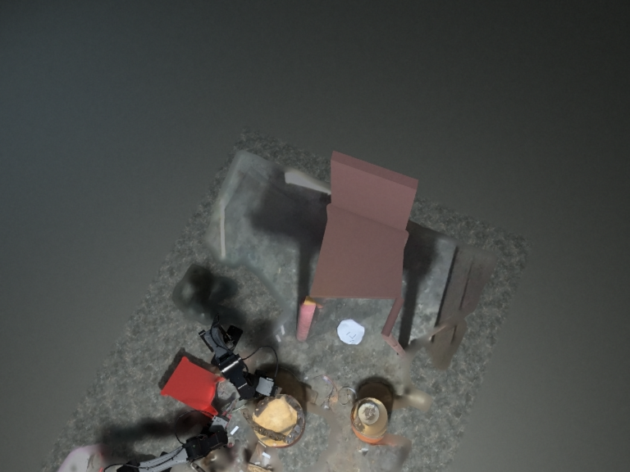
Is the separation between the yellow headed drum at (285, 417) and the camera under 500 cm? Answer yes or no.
yes
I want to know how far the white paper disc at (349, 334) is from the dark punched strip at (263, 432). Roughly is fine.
Around 66 cm.
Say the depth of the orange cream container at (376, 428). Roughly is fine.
Somewhere near 236 cm.
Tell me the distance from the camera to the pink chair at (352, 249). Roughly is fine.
The depth is 238 cm.
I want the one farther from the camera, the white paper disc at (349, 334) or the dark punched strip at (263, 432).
The white paper disc, it's more distant.
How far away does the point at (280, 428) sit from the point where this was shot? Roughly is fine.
It's roughly 225 cm from the lens.
